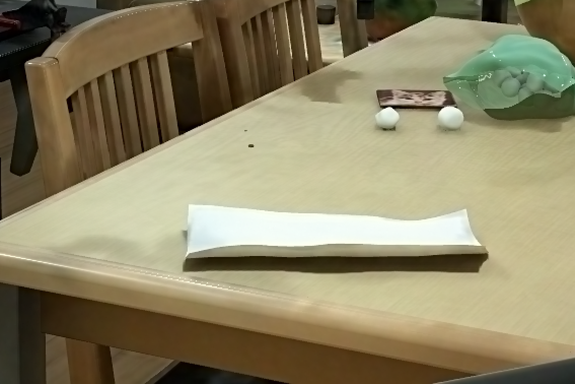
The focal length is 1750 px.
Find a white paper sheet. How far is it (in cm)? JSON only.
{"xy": [447, 235], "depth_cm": 172.5}
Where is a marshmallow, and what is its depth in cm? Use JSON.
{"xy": [452, 122], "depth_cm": 213.8}
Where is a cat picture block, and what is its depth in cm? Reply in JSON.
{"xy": [397, 102], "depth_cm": 225.0}
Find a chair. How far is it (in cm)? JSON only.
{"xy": [68, 66], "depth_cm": 207.6}
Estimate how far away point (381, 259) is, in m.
1.676
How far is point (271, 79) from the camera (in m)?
2.660
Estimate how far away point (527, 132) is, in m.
2.145
